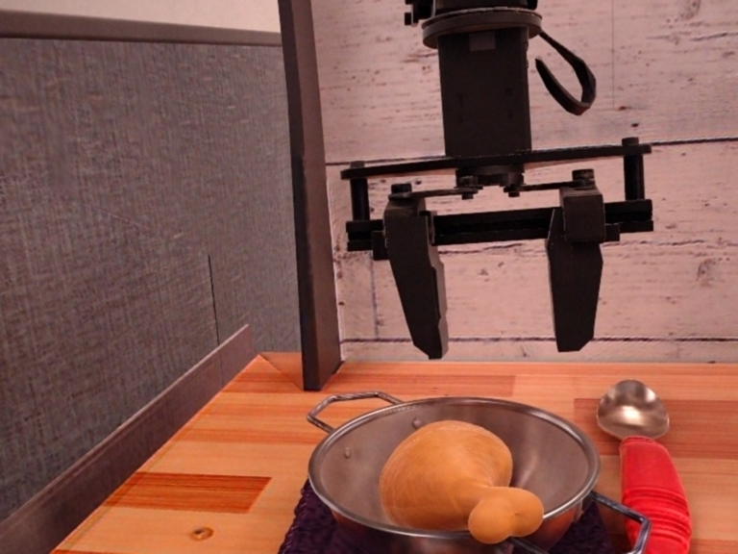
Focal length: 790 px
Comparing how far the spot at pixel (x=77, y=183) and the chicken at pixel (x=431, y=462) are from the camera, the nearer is the chicken at pixel (x=431, y=462).
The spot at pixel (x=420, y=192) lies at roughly 0.253 metres from the camera.
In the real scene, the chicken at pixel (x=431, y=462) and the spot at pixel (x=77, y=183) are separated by 0.277 metres, point to point.
